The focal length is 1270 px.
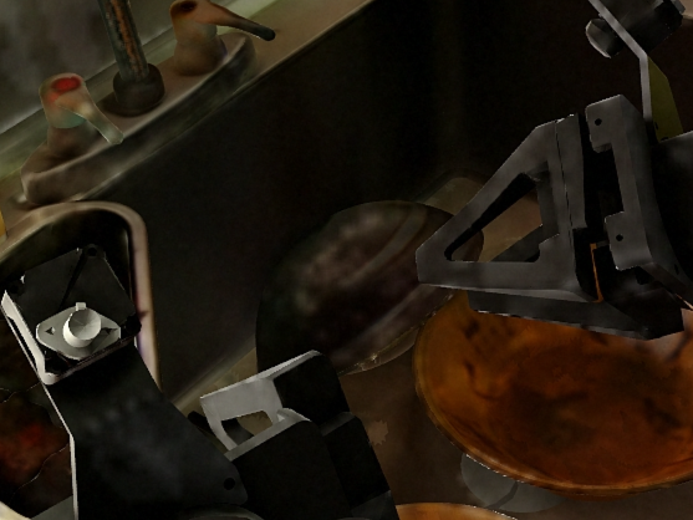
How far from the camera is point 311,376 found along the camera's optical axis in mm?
386

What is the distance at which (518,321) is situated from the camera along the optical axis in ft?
2.593

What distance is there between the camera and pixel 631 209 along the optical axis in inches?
17.44

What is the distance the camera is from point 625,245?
17.35 inches

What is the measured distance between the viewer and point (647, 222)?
445mm

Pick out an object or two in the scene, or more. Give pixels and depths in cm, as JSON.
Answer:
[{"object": "curved tap spout", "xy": [134, 69], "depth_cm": 71.5}, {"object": "tap handle", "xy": [56, 97], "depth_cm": 67.9}]

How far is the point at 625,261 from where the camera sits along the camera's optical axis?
1.448ft

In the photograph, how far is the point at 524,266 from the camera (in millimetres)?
473

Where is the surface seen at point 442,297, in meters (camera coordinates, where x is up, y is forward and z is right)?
(-0.022, 0.738, 0.055)

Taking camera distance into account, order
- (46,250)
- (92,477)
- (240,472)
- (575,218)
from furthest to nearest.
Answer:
(46,250)
(575,218)
(240,472)
(92,477)

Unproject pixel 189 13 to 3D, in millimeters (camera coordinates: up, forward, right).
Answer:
(143, 734, -91)

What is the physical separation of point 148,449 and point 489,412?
1.460 feet

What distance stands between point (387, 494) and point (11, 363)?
0.265 m

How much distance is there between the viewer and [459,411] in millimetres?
731

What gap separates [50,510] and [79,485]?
34 mm

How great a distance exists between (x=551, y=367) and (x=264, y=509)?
450 millimetres

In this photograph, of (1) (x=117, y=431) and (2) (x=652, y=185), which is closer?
(1) (x=117, y=431)

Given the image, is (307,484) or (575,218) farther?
(575,218)
